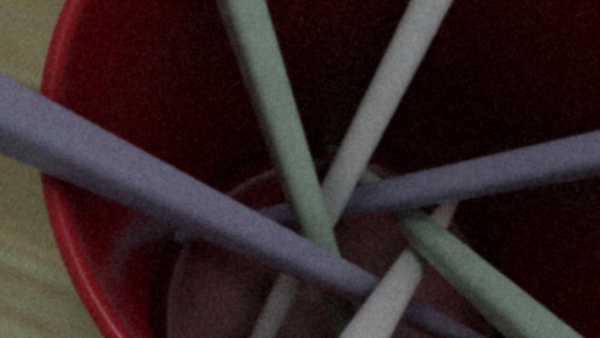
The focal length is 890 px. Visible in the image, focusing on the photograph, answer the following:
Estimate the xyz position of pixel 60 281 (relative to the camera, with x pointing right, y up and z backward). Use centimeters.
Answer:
(-5.7, -2.7, -21.2)

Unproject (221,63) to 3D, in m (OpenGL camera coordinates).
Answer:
(-0.014, 0.019, -0.161)

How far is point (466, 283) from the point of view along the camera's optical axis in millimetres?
130

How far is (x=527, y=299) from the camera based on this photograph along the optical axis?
11.8 centimetres

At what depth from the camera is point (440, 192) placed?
14.6cm

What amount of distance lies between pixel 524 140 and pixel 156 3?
3.23 inches

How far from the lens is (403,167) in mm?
225

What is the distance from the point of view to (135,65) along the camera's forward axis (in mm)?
131

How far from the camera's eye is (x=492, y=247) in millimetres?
217

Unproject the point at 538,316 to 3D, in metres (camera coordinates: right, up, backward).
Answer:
(0.030, -0.019, -0.113)

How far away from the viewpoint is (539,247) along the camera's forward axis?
0.187m

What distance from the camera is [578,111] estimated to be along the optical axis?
0.509 feet

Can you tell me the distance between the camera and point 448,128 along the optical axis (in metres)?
0.196
